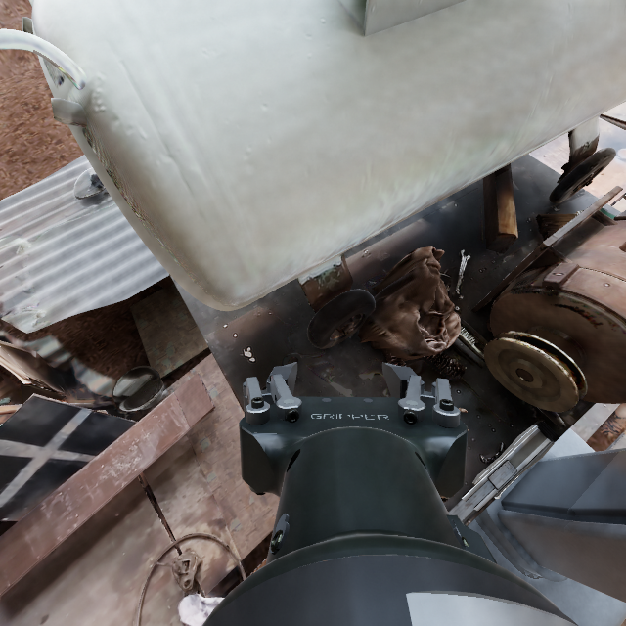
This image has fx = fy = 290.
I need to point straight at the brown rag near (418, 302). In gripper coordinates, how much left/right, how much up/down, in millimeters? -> 112 millimeters right / 34 millimeters up
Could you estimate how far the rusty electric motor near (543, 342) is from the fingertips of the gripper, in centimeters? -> 23.9 centimeters
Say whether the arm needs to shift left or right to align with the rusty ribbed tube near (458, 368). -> Right
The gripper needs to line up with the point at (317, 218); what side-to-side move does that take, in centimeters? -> 1.9 centimeters left
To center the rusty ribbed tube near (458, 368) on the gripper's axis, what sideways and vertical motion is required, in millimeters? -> 179 millimeters right / 63 millimeters down
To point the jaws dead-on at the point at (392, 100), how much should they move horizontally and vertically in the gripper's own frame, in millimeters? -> 39 millimeters right / 205 millimeters up
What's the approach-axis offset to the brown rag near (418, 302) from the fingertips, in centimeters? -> 16.4 centimeters
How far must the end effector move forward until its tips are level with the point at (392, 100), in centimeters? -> 1.7 centimeters
